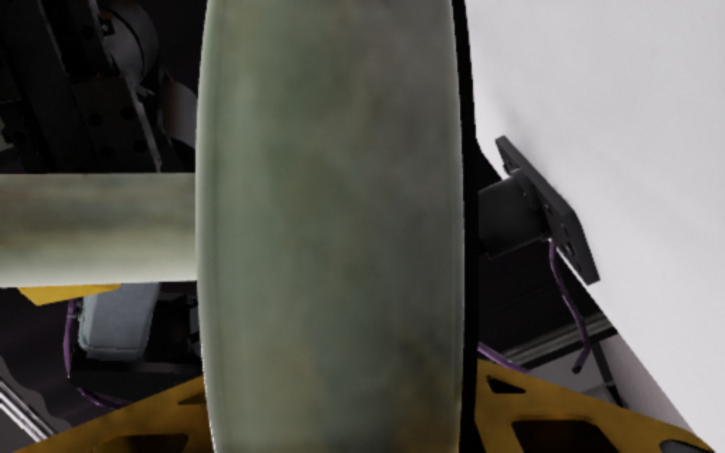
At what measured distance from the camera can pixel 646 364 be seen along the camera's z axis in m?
0.435

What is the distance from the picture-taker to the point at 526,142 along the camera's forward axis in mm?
500

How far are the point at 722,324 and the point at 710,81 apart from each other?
0.412 feet

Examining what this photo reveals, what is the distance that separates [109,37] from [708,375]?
340 mm

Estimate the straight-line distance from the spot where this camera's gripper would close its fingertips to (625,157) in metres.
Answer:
0.223

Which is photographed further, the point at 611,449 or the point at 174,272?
the point at 174,272

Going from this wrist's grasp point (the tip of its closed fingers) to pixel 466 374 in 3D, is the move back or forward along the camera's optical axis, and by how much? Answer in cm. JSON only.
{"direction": "back", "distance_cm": 3.6}

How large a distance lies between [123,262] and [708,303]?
0.802ft

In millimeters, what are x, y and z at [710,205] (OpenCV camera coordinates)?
(124, -7, 209)

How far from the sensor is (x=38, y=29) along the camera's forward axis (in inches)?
9.66

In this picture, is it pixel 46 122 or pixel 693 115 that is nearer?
pixel 693 115

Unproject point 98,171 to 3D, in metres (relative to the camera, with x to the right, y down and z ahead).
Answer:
(-0.125, -0.026, 0.277)

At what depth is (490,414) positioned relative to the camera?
7.5 centimetres

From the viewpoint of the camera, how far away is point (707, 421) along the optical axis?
1.123ft

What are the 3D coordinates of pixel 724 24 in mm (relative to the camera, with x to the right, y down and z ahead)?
(94, -52, 152)

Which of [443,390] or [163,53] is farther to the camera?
[163,53]

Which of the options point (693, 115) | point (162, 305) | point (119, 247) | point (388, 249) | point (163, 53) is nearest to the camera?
point (388, 249)

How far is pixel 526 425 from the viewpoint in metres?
0.074

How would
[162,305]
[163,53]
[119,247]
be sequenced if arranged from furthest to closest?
[163,53], [162,305], [119,247]

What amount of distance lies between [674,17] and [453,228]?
0.157 metres

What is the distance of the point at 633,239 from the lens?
0.320 meters

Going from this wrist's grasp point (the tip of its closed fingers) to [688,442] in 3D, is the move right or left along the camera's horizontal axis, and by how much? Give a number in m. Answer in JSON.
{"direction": "right", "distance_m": 0.039}

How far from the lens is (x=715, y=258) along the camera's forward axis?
0.737ft

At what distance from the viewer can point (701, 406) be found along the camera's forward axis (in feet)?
1.116

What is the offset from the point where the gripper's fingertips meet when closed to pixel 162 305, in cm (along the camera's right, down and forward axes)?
(-19.3, 5.1, 47.4)

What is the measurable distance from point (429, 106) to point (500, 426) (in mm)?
40
